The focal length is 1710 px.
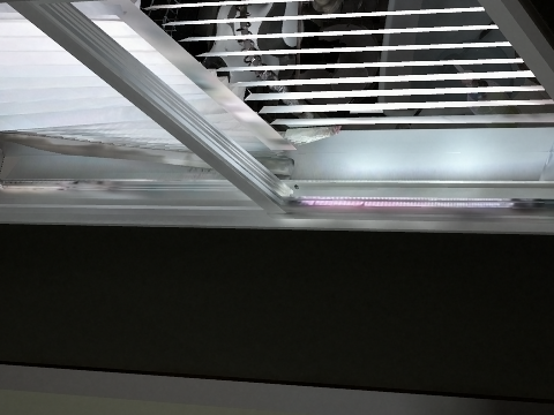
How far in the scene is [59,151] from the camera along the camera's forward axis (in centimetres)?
319.6

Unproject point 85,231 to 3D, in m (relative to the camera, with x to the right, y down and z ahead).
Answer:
(-0.365, 0.045, 3.270)

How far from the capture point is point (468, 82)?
9.616 ft

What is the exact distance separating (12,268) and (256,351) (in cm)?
62.8

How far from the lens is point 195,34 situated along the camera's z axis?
3.467 m

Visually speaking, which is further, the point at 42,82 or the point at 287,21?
the point at 287,21

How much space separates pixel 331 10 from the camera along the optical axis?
3146mm

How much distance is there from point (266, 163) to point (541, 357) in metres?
0.824

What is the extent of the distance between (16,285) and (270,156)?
95.5cm

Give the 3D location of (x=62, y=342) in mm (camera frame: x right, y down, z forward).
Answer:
(-530, 336, 4234)

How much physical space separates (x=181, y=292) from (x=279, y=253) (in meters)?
0.454

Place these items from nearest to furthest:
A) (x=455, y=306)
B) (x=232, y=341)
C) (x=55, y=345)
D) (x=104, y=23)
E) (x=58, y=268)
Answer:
(x=104, y=23), (x=455, y=306), (x=58, y=268), (x=232, y=341), (x=55, y=345)

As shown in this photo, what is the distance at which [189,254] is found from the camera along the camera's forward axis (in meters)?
3.286

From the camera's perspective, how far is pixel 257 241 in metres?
3.126

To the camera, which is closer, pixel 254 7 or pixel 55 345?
pixel 254 7

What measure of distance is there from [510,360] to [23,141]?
1.126 meters

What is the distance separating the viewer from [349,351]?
3.769 metres

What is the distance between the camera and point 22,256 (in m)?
3.532

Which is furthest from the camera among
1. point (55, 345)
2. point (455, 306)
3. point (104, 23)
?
point (55, 345)

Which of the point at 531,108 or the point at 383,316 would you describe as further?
the point at 383,316

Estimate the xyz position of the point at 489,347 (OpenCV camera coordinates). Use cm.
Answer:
(43.7, 28.8, 352.0)

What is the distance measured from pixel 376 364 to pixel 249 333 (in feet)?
0.977

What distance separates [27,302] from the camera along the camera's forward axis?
390.5cm
